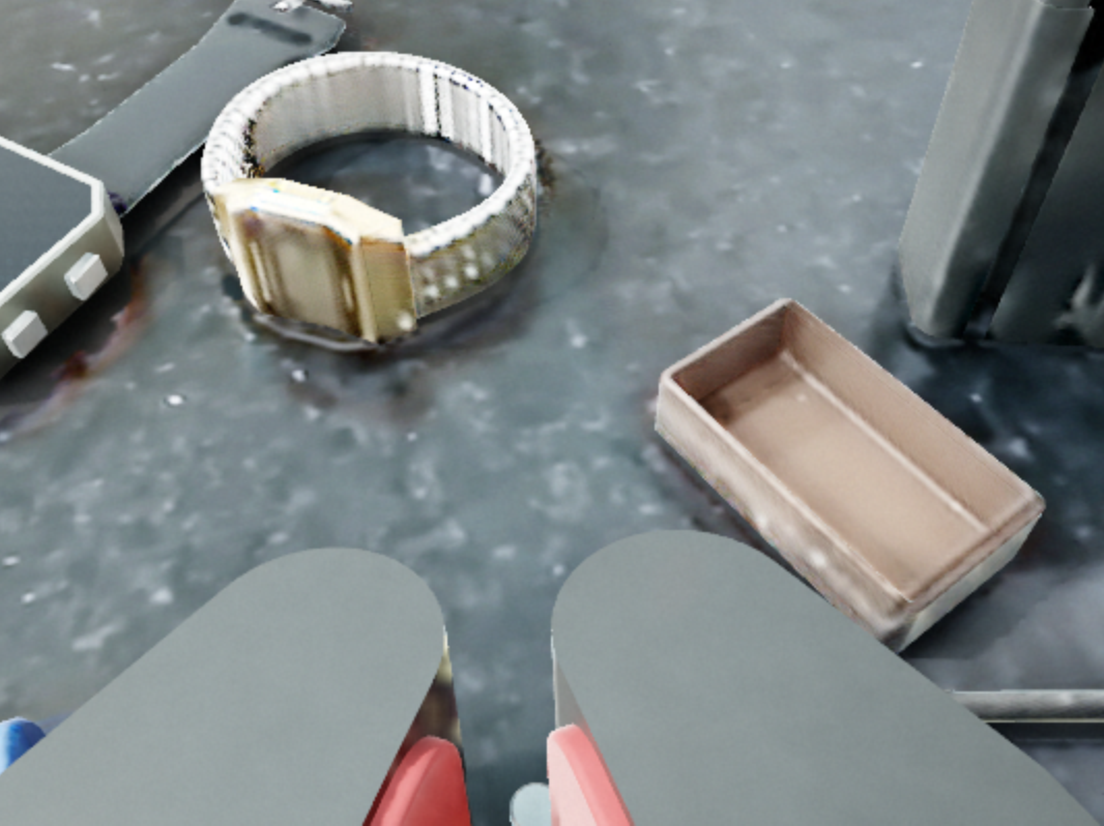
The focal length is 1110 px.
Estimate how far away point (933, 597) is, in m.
0.144
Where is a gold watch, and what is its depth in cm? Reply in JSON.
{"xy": [398, 284], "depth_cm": 18.2}
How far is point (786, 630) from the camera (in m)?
0.105
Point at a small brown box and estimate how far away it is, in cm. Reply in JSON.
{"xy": [953, 520], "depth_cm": 16.3}
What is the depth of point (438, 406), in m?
0.183
